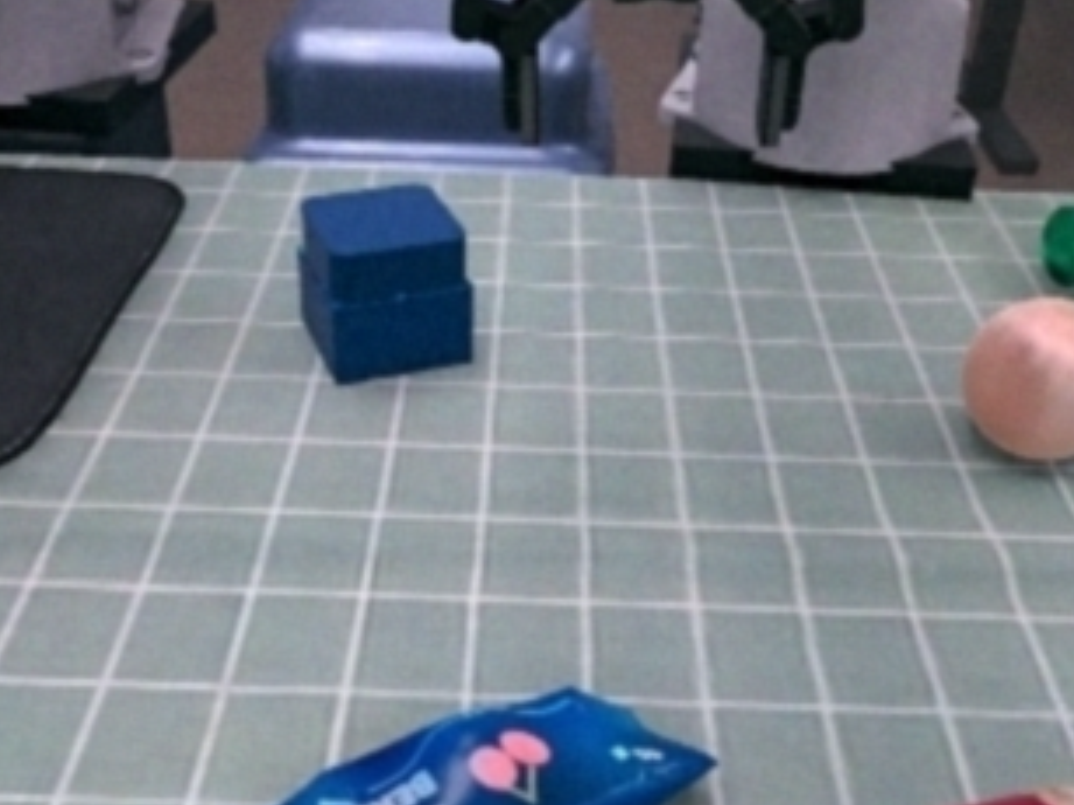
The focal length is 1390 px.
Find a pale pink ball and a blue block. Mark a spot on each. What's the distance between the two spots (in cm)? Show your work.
Pale pink ball: at (1044, 351), depth ≈ 53.3 cm
Blue block: at (407, 260), depth ≈ 57.9 cm
Offset across the image ≈ 25.2 cm
Depth offset = 57.9 - 53.3 = 4.6 cm
Distance = √(offset across the image² + depth offset²) = √(25.2² + 4.6²) = 25.6 cm
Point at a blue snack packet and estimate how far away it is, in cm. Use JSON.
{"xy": [564, 775], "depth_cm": 38.3}
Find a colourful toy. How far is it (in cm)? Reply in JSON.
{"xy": [1068, 253], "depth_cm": 68.6}
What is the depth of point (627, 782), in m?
0.386
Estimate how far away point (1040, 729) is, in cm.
44.1
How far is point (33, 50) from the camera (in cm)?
81.1
